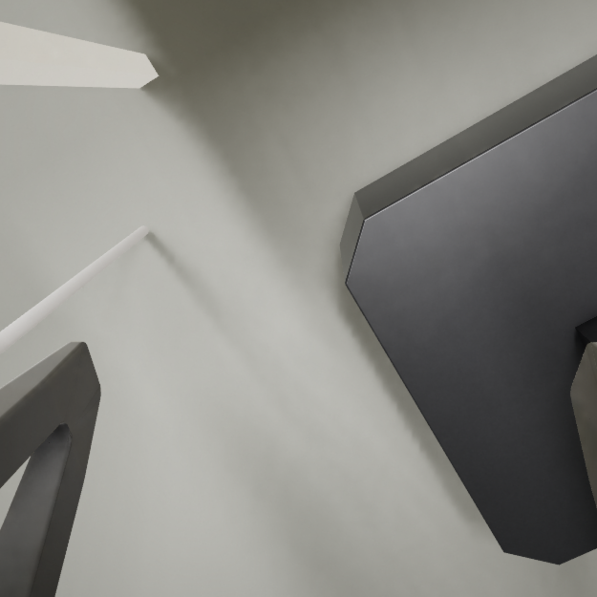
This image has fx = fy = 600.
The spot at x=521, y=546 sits 89.1 cm from the camera.
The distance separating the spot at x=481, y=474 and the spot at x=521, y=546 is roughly 14.2 cm.
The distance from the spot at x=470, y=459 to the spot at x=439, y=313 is 22.5 cm.
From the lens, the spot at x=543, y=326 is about 77.8 cm away.
